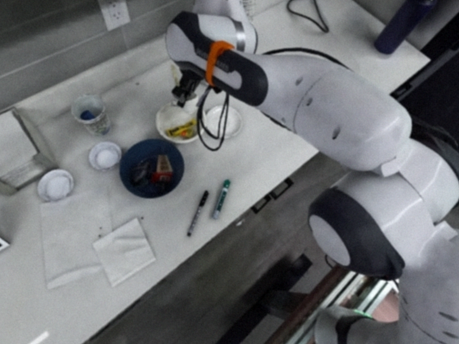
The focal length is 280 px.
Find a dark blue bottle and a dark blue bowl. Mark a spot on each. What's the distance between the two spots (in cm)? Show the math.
Dark blue bottle: pixel (402, 18), depth: about 99.1 cm
Dark blue bowl: pixel (153, 147), depth: about 82.2 cm
Offset across the image: about 97.1 cm
Depth offset = 99.1 - 82.2 = 16.9 cm
Distance = sqrt(offset across the image^2 + depth offset^2) = sqrt(97.1^2 + 16.9^2) = 98.6 cm
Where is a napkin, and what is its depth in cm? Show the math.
Position in the image: (128, 238)
Edge pixels: (112, 232), (135, 271)
Size in pixels = sqrt((135 - 112)^2 + (271 - 232)^2) = 45 px
True size: about 12.1 cm
Distance from the camera = focal length * true size / size in pixels = 280 * 12.1 / 45 = 75.3 cm
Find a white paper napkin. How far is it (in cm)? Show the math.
Position in the image: (84, 225)
Edge pixels: (72, 196), (81, 277)
Size in pixels = sqrt((81 - 72)^2 + (277 - 196)^2) = 81 px
True size: about 21.6 cm
Distance from the camera = focal length * true size / size in pixels = 280 * 21.6 / 81 = 74.7 cm
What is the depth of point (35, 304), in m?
0.662
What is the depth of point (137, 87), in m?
0.954
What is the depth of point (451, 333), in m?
0.309
